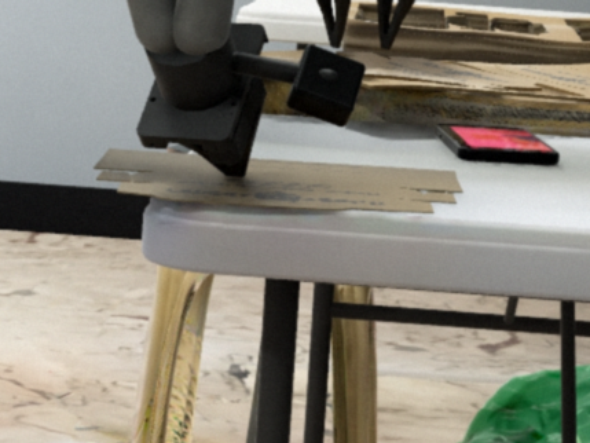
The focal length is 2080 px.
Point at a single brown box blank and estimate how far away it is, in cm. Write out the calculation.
Position in the image: (344, 178)
Edge pixels: (101, 172), (453, 195)
Apparent size = √((453 - 101)² + (195 - 172)²) = 353 px
Physical size ≈ 24.5 cm
Depth = focal length × physical size / apparent size = 2080 × 24.5 / 353 = 144.4 cm
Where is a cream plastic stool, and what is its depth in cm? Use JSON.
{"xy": [169, 368], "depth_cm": 296.2}
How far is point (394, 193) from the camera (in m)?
1.431
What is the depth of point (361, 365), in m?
2.967
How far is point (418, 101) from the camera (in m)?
1.857
